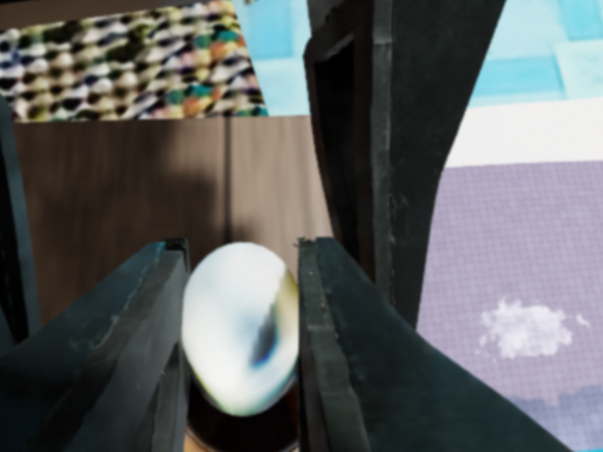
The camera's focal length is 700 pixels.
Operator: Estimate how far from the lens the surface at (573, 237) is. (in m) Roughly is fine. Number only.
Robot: 0.24
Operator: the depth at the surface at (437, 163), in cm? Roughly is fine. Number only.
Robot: 10
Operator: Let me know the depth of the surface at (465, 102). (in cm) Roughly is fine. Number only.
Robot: 10
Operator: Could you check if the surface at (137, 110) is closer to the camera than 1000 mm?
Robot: Yes.
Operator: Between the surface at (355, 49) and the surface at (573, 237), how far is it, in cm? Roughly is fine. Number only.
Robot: 16
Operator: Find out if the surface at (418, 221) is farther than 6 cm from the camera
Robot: Yes.
